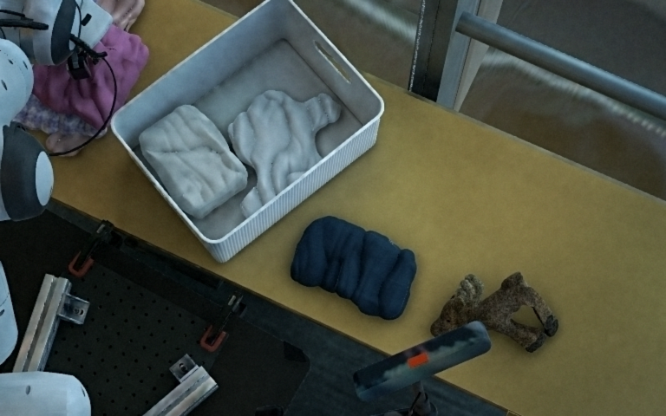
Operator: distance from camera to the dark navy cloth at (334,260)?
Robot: 6.7 feet.
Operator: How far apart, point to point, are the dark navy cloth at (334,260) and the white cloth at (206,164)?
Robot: 0.9 feet.
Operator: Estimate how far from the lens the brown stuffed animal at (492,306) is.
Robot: 6.5 feet.
